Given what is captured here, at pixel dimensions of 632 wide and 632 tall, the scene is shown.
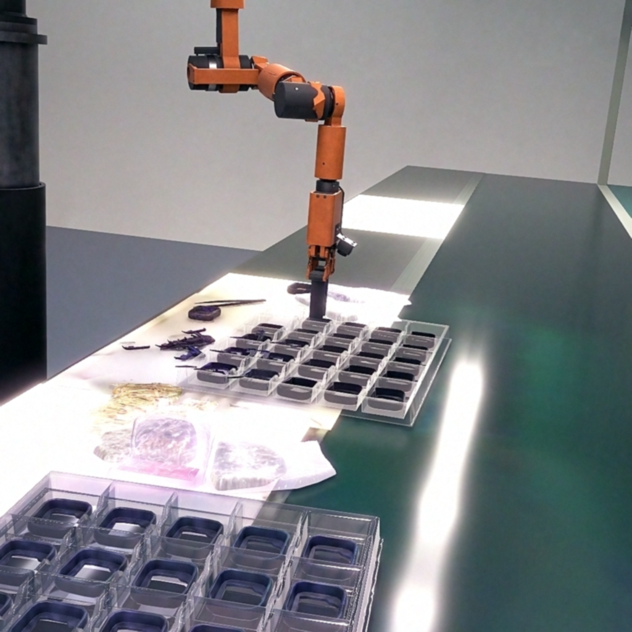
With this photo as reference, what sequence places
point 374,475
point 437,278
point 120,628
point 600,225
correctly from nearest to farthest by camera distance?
1. point 120,628
2. point 374,475
3. point 437,278
4. point 600,225

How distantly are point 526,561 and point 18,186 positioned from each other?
39.70 inches

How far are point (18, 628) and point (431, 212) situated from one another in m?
2.428

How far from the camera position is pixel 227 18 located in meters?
1.558

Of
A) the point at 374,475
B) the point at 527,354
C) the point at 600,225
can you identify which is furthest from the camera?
the point at 600,225

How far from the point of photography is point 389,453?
3.331 ft

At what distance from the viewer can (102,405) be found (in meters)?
1.074

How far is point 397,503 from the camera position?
896 mm

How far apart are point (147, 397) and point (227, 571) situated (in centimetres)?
43.7

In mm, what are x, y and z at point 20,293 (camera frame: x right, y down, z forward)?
(-485, -37, 1466)

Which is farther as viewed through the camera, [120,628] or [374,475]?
[374,475]

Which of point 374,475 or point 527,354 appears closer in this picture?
point 374,475

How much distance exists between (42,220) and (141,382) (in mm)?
454

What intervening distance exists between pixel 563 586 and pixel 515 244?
1744 mm

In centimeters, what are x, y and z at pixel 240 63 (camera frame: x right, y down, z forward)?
(-13.4, -44.6, 158.1)

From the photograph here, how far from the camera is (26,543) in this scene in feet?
2.351

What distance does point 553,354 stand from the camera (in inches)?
56.80

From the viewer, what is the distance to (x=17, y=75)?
1387 mm

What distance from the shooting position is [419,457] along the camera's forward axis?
3.318ft

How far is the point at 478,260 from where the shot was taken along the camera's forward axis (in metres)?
2.175

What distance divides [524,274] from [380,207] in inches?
37.39

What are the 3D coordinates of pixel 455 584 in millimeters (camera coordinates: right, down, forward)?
(119, 228, 759)

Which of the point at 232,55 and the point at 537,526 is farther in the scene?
the point at 232,55
